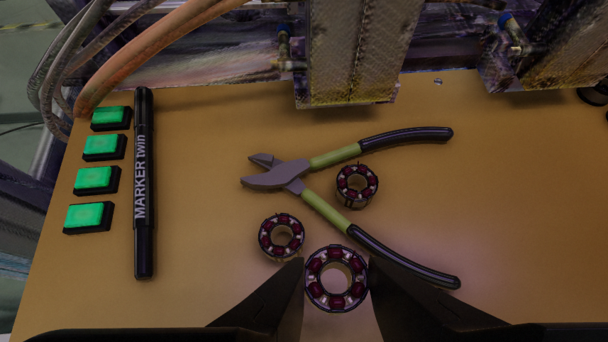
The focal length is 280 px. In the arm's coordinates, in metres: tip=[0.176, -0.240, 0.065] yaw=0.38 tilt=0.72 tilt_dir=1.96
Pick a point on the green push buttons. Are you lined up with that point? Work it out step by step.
Green push buttons: pixel (98, 212)
Where the gripper would land if lowered straight down: (325, 289)
Error right in the picture ≈ -0.135 m
Error up in the picture ≈ 0.043 m
Picture right, in the arm's axes = (cos(yaw), sin(yaw)) = (cos(0.38), sin(0.38)) = (0.929, 0.371)
Picture up, in the arm's axes = (-sin(yaw), cos(yaw)) = (-0.371, 0.929)
Move = error right × picture right + error up × picture up = -0.135 × (0.929, 0.371) + 0.043 × (-0.371, 0.929) = (-0.141, -0.010) m
Goal = tip + move = (0.176, -0.240) + (-0.141, -0.010) = (0.035, -0.250) m
Length of the move = √((-0.141)² + (-0.010)²) = 0.141 m
Lined up (within 0.02 m)? 0.141 ≥ 0.02, so no
